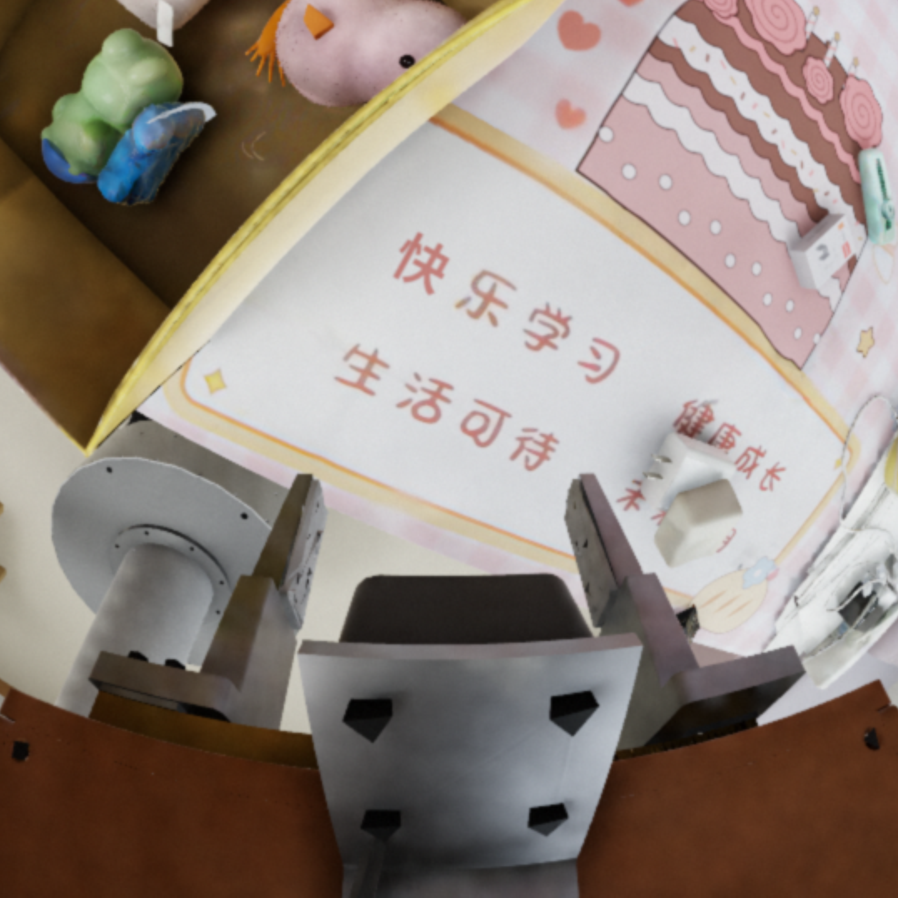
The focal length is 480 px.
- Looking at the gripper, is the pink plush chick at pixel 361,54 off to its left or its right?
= left
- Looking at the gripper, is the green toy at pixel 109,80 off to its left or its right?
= left
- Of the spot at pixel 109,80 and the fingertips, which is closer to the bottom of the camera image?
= the fingertips
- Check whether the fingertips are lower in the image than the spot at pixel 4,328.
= yes
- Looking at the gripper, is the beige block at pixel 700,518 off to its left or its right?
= right
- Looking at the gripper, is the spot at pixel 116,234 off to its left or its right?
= left
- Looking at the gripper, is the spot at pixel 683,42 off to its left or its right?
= right
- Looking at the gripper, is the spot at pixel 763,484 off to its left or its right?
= right
